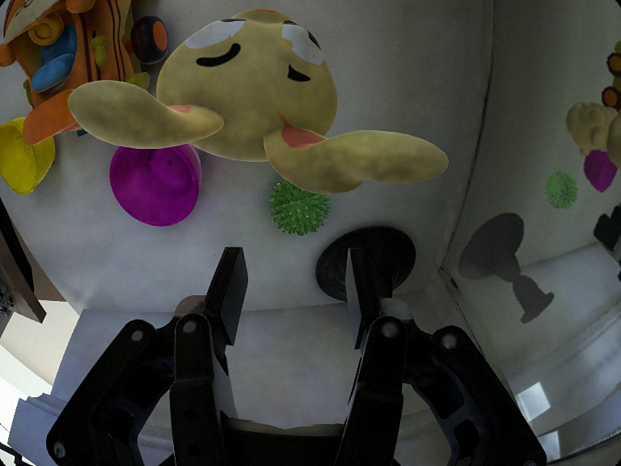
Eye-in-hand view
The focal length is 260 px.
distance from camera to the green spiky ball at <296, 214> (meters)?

Roughly 0.155 m

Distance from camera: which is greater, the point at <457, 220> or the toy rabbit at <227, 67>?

The point at <457, 220>

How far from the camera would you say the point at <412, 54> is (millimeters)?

Roughly 131 mm

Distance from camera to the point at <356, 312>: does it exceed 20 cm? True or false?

False

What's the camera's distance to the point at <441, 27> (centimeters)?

Roughly 11.8 cm

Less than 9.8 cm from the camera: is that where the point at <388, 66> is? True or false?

False

